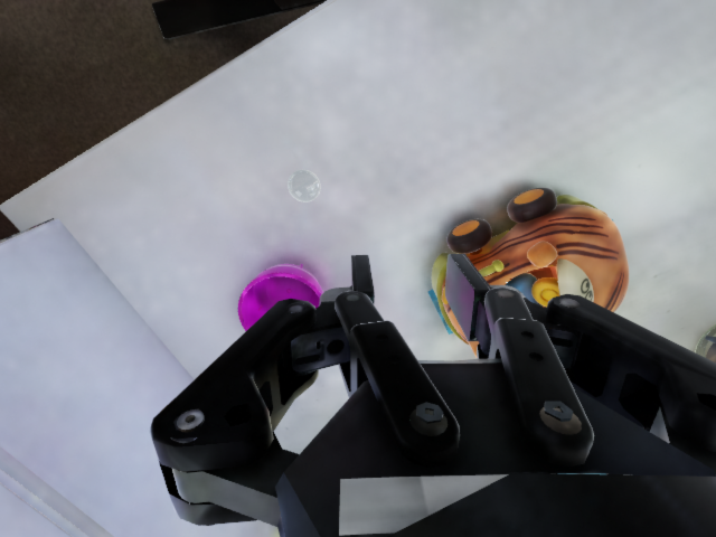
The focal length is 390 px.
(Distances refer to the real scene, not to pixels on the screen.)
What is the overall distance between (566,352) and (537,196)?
0.485 feet

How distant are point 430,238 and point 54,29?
1185mm

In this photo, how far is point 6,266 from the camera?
0.704ft

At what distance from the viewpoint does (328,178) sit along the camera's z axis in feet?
0.84

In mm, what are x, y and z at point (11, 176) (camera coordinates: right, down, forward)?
(-978, -261, 1081)

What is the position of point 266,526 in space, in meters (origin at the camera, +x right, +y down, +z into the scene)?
(-0.077, 0.218, 0.327)

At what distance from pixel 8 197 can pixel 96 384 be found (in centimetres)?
124.6

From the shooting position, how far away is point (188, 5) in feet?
2.83

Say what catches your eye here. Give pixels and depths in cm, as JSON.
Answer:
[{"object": "clear glass gem", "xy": [304, 185], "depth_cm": 25.0}]

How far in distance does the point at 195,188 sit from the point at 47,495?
18.1cm

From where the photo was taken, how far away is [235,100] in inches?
9.27

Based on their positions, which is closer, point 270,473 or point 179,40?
point 270,473

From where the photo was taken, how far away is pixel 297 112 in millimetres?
239

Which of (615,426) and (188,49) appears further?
(188,49)

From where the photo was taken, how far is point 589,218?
22.5 cm

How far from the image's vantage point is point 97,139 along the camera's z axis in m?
1.05

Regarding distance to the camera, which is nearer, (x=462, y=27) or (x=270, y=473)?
(x=270, y=473)

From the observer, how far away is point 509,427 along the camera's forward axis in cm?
8.0
